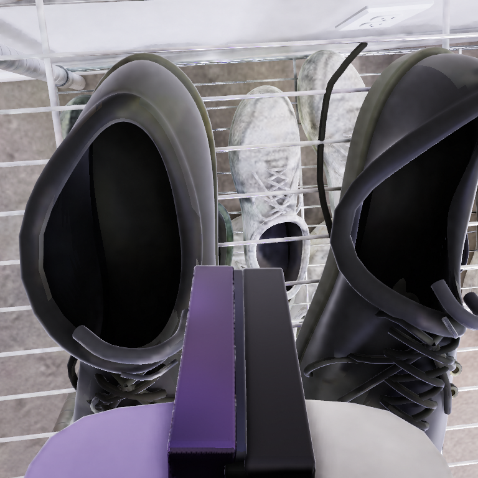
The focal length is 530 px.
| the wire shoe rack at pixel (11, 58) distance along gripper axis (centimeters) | 25 |
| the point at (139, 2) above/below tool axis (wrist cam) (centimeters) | 5 up |
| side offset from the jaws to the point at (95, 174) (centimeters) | 8 left |
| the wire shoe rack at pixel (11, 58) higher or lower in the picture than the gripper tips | higher |
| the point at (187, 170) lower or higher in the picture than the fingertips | higher |
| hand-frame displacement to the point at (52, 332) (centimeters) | 9 left, 10 down, 14 forward |
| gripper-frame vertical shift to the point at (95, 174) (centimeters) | 4 down |
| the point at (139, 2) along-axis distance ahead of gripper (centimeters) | 43 |
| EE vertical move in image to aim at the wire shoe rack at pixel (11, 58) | up |
